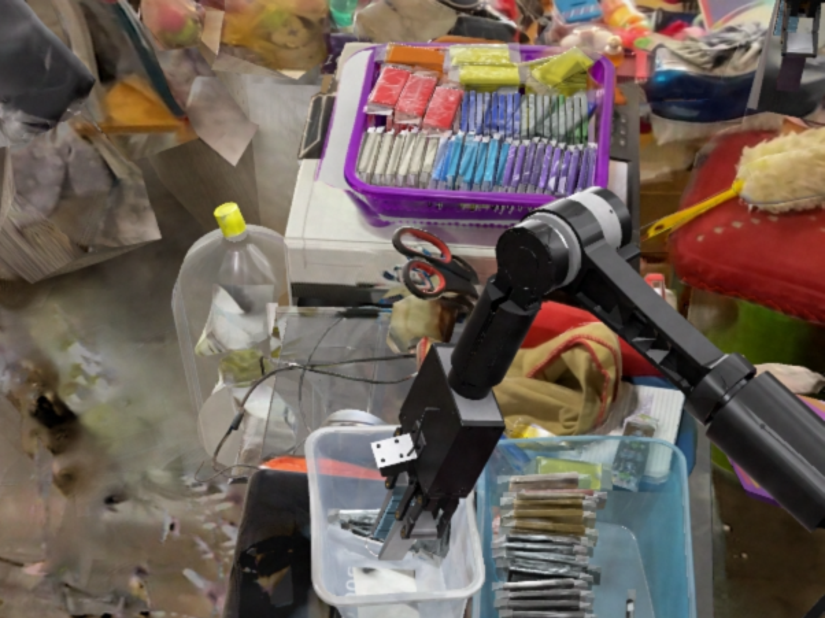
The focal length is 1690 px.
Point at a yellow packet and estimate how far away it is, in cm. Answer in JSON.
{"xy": [498, 52], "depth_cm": 194.6}
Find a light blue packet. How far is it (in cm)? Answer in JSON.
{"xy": [450, 171], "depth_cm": 182.8}
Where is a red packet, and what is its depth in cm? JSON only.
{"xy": [422, 78], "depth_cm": 192.1}
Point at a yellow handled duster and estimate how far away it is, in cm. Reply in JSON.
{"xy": [762, 180], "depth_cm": 266.5}
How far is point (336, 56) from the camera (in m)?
2.864
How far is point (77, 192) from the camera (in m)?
3.033
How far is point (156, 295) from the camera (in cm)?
342.4
